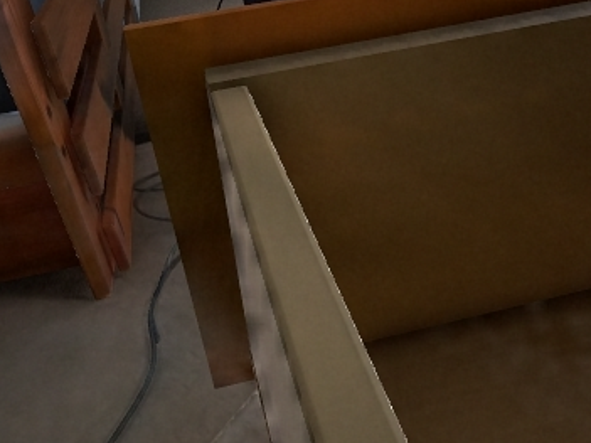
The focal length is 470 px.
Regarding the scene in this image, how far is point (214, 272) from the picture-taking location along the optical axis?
0.155 m

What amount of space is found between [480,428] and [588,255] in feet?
0.246

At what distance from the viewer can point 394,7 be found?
4.36 inches

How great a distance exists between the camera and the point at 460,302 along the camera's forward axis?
0.621ft

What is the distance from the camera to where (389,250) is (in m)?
0.158

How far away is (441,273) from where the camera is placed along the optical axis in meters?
0.174

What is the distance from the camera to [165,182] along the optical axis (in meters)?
0.126

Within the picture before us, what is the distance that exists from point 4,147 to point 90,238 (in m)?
0.224

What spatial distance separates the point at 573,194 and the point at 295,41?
10.9cm

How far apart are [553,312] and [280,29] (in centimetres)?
15.6

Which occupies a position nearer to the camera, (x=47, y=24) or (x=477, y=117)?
(x=477, y=117)

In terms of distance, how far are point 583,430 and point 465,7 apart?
134 millimetres

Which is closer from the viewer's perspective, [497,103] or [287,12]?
[287,12]

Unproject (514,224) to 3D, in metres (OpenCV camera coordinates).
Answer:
(0.070, -0.001, 0.167)

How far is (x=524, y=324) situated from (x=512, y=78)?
10.5cm

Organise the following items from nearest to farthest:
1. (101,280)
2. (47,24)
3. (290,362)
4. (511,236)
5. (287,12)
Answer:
(290,362) < (287,12) < (511,236) < (47,24) < (101,280)

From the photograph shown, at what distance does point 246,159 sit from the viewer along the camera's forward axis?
84 millimetres

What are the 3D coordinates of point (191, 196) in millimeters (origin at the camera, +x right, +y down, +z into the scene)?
(-31, -8, 132)

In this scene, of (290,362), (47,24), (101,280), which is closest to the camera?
(290,362)

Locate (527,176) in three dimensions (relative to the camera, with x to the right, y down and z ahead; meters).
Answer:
(0.069, -0.016, 0.153)

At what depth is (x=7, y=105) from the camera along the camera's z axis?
2.249ft

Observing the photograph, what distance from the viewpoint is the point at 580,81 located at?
0.133 m

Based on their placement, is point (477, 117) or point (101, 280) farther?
point (101, 280)
